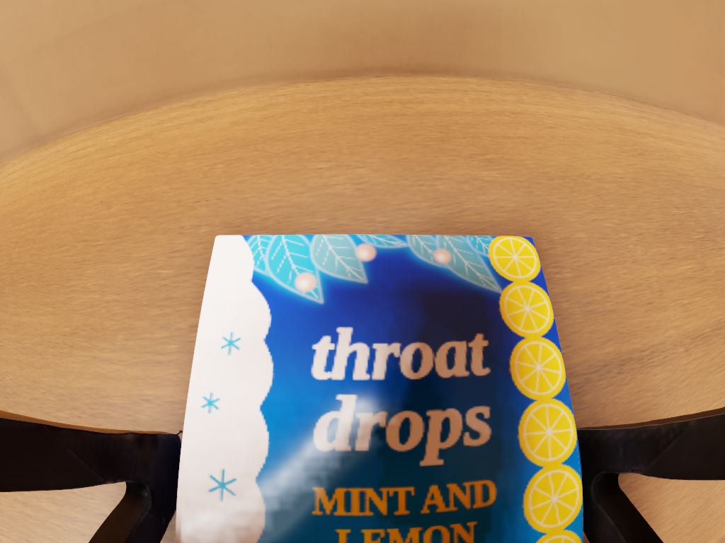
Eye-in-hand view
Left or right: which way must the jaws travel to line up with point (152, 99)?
left
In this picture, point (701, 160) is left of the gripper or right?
right
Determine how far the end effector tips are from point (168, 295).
roughly 85 mm
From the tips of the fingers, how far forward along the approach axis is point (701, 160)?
roughly 87 mm
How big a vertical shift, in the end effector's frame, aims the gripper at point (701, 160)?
up: 125 mm
